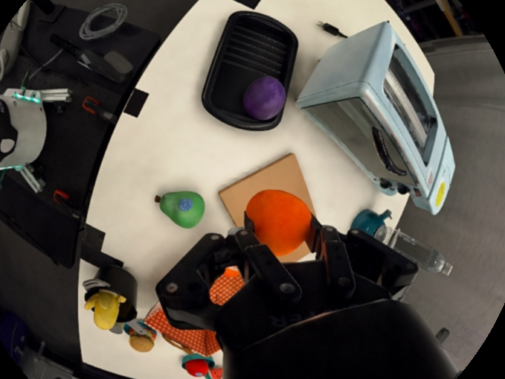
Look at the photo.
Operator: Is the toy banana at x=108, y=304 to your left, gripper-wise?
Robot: yes
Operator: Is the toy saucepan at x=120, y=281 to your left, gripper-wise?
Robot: yes
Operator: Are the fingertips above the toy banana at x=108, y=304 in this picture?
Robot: yes
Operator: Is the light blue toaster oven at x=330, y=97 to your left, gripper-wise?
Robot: no
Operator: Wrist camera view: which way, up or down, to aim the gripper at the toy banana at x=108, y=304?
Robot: down
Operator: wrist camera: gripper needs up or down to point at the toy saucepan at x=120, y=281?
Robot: down
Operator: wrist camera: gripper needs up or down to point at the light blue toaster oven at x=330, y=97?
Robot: up
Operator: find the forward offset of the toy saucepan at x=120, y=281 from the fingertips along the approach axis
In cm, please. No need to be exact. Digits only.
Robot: 9
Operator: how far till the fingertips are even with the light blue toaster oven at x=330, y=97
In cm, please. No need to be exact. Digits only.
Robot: 12
